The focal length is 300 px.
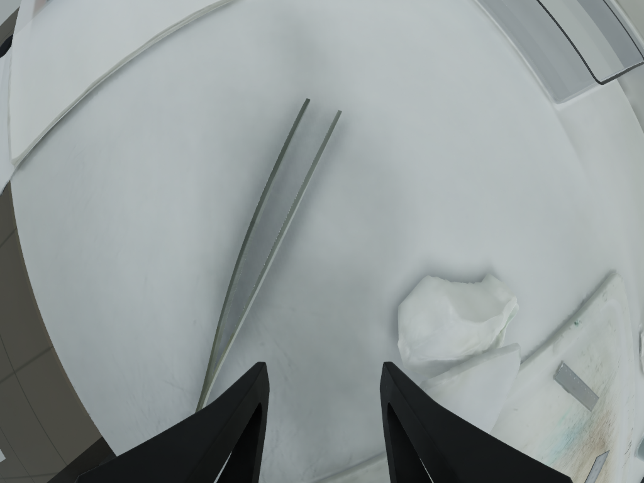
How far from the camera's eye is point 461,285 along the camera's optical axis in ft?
0.498

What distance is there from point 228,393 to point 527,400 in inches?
7.64

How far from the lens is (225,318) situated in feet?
0.485

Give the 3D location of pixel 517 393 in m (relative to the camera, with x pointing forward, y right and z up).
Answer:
(0.150, 0.127, -0.099)

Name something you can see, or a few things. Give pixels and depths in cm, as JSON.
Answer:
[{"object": "long steel tweezers", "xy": [249, 236], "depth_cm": 14.5}, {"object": "grey metal strip", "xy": [568, 382], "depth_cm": 15.0}]

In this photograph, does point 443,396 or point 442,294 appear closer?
point 443,396

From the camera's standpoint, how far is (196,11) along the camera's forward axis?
156 mm

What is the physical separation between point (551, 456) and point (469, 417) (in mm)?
154

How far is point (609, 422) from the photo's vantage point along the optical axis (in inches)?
5.94

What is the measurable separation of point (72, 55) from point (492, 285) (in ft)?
1.129

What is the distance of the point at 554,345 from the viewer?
0.152 meters

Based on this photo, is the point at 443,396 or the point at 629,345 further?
the point at 629,345

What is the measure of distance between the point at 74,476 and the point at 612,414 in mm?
557

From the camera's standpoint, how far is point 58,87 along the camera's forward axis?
0.485 feet

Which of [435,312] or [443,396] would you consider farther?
[435,312]

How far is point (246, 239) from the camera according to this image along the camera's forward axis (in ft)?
0.474

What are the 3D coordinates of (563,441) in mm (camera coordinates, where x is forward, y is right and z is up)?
(148, 195, -161)

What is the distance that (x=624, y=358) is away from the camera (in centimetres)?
15.6
